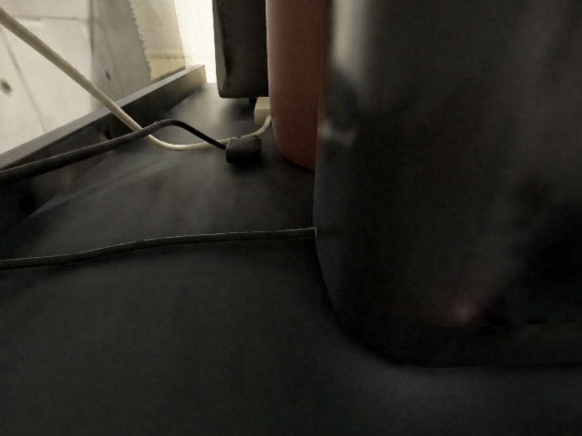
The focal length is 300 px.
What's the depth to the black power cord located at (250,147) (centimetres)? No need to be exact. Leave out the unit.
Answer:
29
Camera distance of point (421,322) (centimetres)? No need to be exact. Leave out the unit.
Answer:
10
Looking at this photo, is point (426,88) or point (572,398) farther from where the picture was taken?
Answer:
point (572,398)
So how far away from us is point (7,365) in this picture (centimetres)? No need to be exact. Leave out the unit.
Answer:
12
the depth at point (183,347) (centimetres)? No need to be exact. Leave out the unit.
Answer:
12
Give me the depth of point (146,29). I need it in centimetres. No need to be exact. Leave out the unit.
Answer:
47
